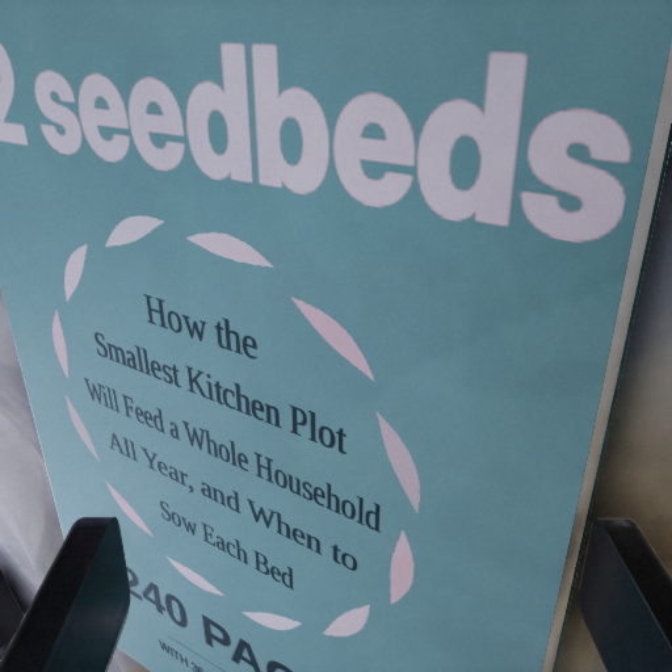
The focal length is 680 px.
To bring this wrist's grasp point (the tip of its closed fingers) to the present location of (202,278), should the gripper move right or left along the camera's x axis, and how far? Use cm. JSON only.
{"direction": "left", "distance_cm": 3.2}

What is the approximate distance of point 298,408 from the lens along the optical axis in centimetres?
14.5

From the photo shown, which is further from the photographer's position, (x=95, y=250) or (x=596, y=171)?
(x=95, y=250)

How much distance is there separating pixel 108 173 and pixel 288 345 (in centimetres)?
5.7

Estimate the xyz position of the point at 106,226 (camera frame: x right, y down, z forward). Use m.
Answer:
(-0.053, -0.025, 0.158)

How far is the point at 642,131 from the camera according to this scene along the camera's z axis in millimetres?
87

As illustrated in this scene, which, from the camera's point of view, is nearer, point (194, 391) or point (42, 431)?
point (194, 391)

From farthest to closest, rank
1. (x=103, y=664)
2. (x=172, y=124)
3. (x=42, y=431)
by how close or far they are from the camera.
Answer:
(x=42, y=431)
(x=172, y=124)
(x=103, y=664)

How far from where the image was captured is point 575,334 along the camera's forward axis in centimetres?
10.3

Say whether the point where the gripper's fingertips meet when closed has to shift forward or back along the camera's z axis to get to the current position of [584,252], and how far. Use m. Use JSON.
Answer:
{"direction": "back", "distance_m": 0.039}

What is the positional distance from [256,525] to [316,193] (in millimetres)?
89

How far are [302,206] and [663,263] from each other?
6.2cm

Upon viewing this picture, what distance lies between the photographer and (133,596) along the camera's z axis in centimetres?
22.6

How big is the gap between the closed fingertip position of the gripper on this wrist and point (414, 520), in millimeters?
12

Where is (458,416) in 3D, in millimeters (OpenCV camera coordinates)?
(22, 14, 121)

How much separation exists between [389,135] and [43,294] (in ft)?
0.391

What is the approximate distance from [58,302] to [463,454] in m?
0.118

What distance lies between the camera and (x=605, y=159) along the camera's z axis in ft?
0.299

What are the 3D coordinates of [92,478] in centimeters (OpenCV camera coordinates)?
(-7.5, 4.4, 21.1)

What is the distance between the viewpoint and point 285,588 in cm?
17.3

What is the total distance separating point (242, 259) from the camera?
0.137 meters

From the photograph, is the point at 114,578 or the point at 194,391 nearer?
the point at 114,578

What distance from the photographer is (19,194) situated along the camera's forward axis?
174mm

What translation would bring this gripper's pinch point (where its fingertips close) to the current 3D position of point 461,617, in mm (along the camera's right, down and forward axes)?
(22, 23, 4)

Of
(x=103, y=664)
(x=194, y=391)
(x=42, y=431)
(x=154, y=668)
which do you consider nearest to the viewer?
(x=103, y=664)

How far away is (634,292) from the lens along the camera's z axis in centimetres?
11.0

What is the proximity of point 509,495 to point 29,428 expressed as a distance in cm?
18.5
